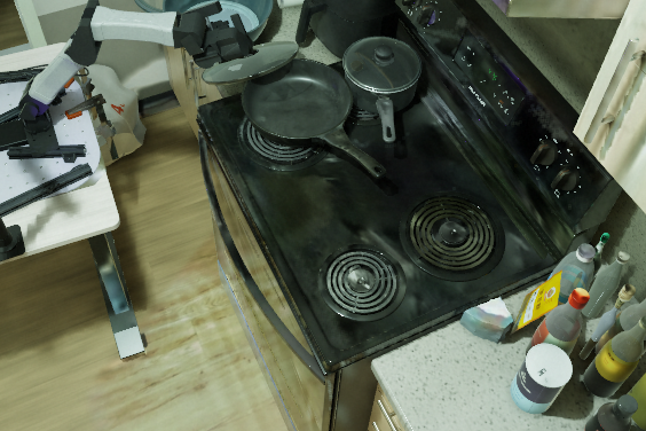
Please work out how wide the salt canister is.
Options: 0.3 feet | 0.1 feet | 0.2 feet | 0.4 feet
0.3 feet

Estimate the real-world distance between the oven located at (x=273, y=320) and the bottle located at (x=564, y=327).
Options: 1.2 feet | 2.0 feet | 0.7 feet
2.0 feet

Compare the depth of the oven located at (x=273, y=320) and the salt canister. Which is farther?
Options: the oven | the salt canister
the oven

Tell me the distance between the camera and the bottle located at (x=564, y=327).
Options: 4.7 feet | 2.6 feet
4.7 feet

